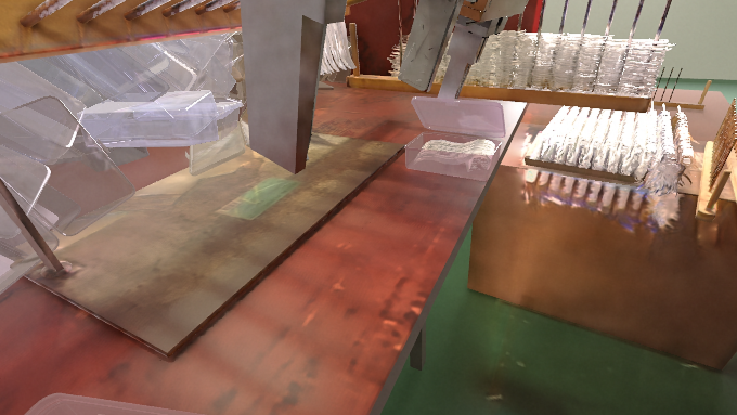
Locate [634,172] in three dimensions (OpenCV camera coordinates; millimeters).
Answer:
(632, -83, 784)

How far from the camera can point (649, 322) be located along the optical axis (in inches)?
40.01

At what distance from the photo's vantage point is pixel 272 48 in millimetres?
75

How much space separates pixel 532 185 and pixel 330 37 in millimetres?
850

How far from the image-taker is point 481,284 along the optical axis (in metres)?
1.299

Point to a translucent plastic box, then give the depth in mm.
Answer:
[477, 113], 321 mm

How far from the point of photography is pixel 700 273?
872mm

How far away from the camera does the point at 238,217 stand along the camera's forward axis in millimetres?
283

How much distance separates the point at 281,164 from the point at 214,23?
0.266 m

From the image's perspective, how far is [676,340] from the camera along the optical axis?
100.0 cm

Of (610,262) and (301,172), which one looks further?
(610,262)

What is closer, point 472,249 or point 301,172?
point 301,172

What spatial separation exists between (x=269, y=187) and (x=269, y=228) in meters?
0.069

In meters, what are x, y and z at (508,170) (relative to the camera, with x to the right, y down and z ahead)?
(0.420, -0.111, 1.008)

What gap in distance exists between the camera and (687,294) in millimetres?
916

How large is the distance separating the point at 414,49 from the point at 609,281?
1168mm

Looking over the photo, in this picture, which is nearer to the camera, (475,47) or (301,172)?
(475,47)

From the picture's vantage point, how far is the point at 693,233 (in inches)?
32.90

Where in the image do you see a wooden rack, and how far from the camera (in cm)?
[613,102], 45.8 cm
